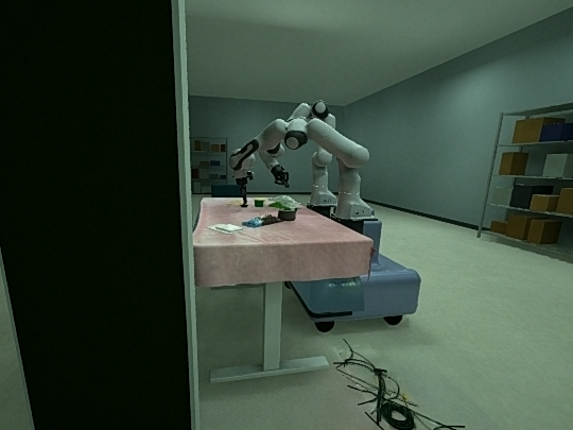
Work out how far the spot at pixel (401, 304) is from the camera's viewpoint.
approximately 5.7 ft
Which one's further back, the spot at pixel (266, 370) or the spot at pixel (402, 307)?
the spot at pixel (402, 307)
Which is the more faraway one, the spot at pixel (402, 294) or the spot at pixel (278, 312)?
the spot at pixel (402, 294)
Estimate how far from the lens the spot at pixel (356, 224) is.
approximately 5.0 ft
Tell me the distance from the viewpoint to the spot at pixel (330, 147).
approximately 4.8 ft
